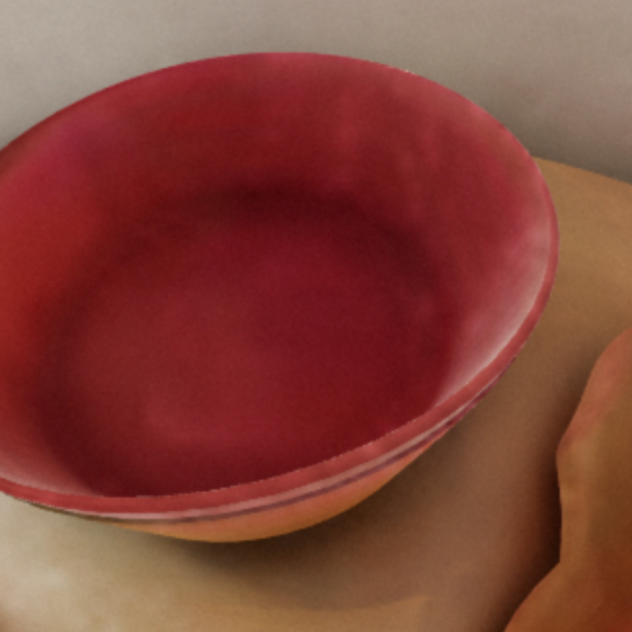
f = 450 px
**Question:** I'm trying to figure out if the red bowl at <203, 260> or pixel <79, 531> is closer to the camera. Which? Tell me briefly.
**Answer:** That's pixel <79, 531>.

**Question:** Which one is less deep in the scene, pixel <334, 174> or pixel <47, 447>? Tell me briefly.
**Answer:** It's pixel <47, 447>.

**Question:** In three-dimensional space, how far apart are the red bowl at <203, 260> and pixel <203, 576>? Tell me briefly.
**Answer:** It comes to 0.082 meters.

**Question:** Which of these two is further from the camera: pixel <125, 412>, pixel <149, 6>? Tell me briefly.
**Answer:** That would be pixel <149, 6>.

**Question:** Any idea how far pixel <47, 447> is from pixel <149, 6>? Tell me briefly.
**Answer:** About 0.192 meters.

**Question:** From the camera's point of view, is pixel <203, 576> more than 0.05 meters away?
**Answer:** yes

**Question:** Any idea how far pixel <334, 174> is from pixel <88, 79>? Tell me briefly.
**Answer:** About 0.158 meters apart.

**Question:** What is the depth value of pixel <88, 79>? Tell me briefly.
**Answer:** Looks like 0.191 meters.

